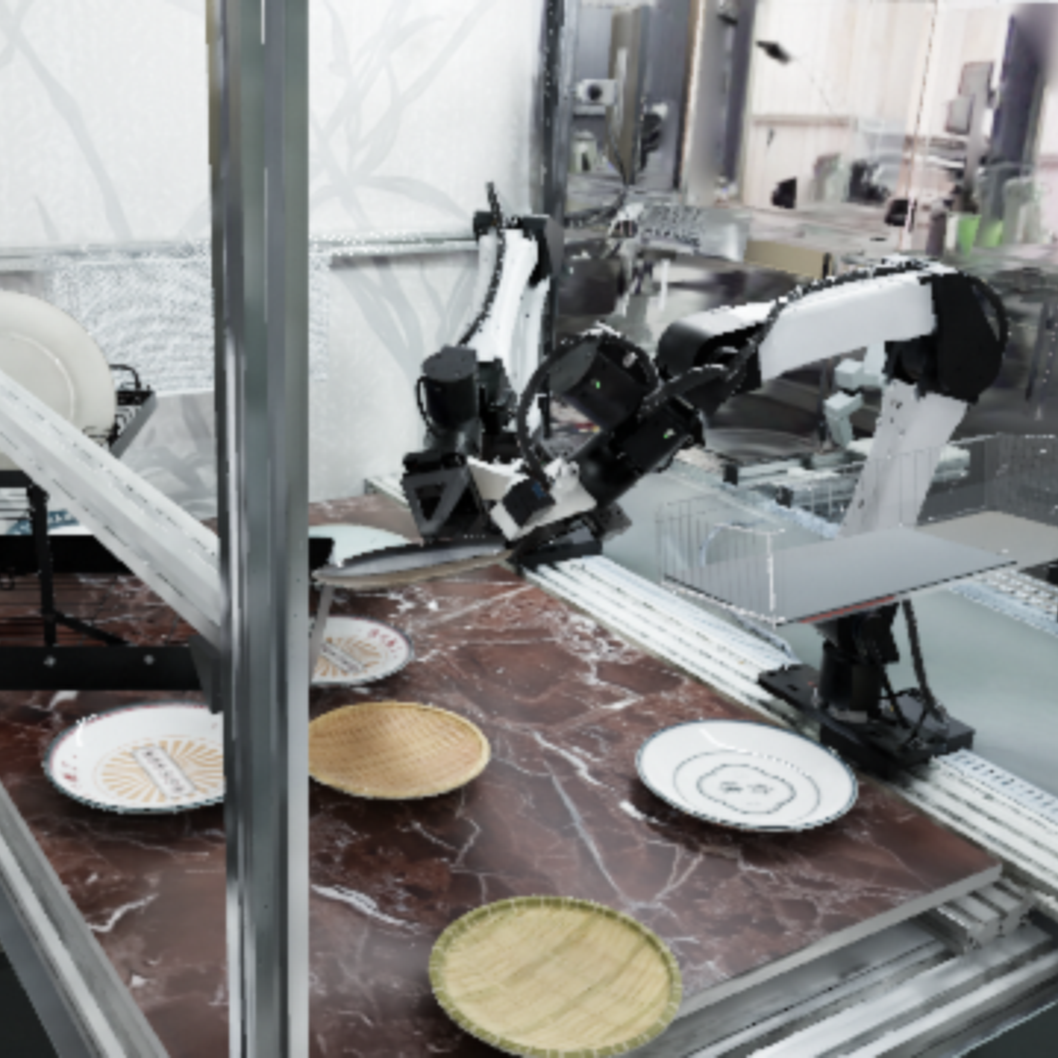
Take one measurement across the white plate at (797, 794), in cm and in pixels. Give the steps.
True span ≈ 19.9 cm
Opposite edges: (641, 775), (854, 775)
Span in pixels = 854 − 641 = 213 px
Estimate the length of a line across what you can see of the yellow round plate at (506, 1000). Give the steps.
True span ≈ 17.8 cm
Opposite edges: (429, 977), (681, 977)
Span in pixels = 681 − 429 = 252 px
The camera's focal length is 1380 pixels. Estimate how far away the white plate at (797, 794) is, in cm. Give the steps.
Distance from the camera = focal length × true span ÷ span in pixels = 1380 × 19.9 ÷ 213 = 128.9 cm
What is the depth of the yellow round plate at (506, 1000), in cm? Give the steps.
Distance from the camera = focal length × true span ÷ span in pixels = 1380 × 17.8 ÷ 252 = 97.5 cm
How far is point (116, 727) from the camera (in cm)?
129.0
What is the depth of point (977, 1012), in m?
1.080
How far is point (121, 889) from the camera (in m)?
1.076
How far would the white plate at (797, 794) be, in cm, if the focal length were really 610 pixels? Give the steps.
Distance from the camera = focal length × true span ÷ span in pixels = 610 × 19.9 ÷ 213 = 57.0 cm
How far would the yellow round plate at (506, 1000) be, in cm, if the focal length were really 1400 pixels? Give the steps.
Distance from the camera = focal length × true span ÷ span in pixels = 1400 × 17.8 ÷ 252 = 98.9 cm
